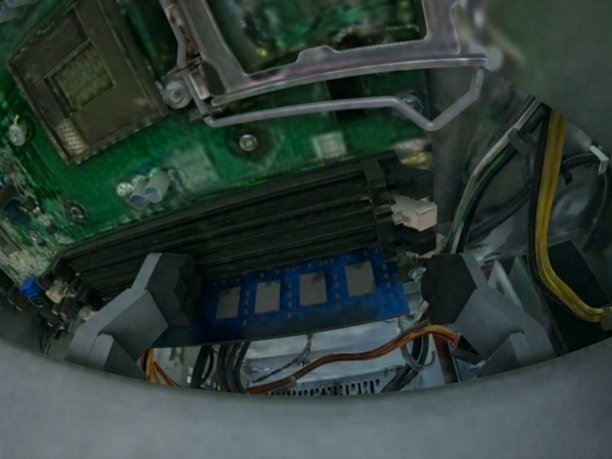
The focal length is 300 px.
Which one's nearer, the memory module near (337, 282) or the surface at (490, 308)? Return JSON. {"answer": "surface at (490, 308)"}
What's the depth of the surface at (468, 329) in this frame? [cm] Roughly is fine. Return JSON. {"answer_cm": 8}
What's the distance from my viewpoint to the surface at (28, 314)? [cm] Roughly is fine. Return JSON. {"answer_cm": 14}
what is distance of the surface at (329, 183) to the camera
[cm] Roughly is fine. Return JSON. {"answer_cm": 8}
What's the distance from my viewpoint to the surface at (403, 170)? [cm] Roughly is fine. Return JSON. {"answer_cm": 7}
